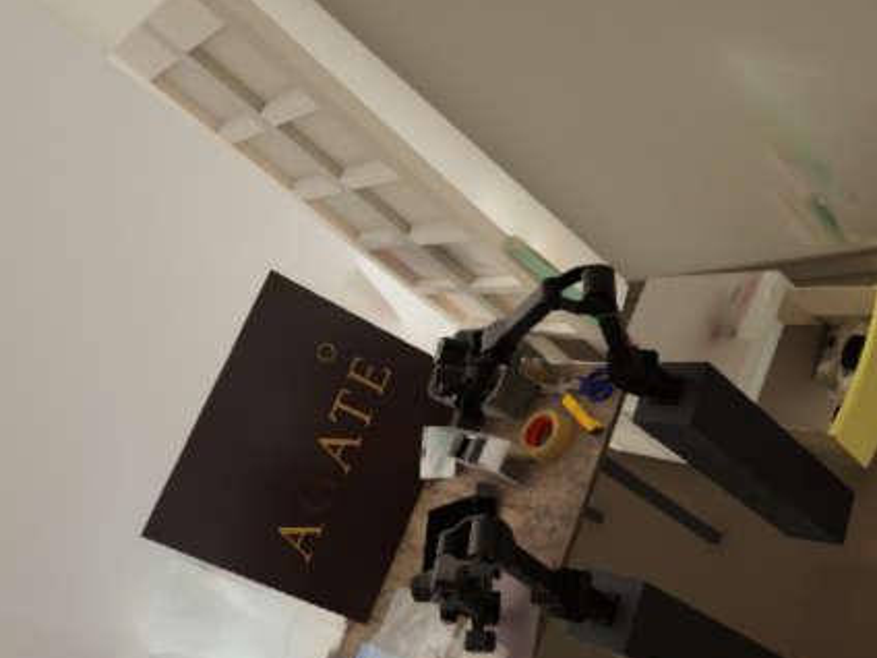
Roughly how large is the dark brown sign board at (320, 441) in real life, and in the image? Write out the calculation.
Physical span ≈ 70.6 cm
Endpoints: (252, 581), (376, 327)
Span in pixels = √((376 − 252)² + (581 − 327)²) = 283 px
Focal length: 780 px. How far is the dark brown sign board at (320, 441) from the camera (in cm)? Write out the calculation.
Depth = focal length × physical span ÷ span in pixels = 780 × 70.6 ÷ 283 = 194.6 cm
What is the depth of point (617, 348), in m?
1.476
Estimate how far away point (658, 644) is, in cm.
148.7
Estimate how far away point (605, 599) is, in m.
1.450
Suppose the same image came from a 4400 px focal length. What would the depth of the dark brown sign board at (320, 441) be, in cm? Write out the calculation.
Depth = focal length × physical span ÷ span in pixels = 4400 × 70.6 ÷ 283 = 1097.7 cm
